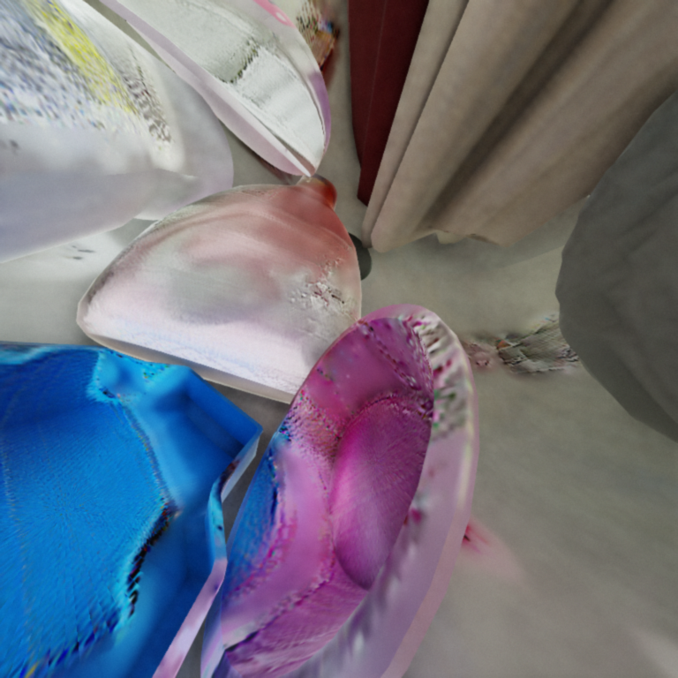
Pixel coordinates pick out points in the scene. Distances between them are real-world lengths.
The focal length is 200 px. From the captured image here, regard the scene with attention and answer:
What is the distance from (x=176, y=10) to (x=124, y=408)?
0.544 ft

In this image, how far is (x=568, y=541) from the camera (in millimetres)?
69

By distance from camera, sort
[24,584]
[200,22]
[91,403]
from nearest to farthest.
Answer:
[24,584] < [91,403] < [200,22]

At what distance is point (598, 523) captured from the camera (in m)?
0.077

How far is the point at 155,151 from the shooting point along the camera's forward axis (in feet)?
0.237

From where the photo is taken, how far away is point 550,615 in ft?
0.161

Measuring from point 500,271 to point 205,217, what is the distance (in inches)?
9.56

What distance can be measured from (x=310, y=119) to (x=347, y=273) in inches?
3.51

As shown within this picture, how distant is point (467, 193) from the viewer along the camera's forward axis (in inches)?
4.54

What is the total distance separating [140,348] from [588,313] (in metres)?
0.170

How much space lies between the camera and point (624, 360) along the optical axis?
0.067 meters

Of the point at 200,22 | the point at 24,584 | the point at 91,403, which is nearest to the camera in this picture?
the point at 24,584

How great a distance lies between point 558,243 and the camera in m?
0.172

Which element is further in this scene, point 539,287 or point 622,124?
point 539,287

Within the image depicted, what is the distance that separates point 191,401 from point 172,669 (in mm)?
76

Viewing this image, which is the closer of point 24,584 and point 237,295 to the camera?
point 24,584

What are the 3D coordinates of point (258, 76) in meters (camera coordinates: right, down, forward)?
(-0.039, -0.128, 0.096)

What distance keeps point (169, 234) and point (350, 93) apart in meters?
0.236

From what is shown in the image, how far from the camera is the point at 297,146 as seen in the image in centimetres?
10.6

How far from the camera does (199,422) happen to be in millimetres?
77

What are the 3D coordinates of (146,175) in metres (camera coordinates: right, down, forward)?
(-0.068, -0.058, 0.069)

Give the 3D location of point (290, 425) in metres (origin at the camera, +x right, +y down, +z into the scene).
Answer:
(-0.018, 0.032, 0.074)

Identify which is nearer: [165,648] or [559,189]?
[165,648]
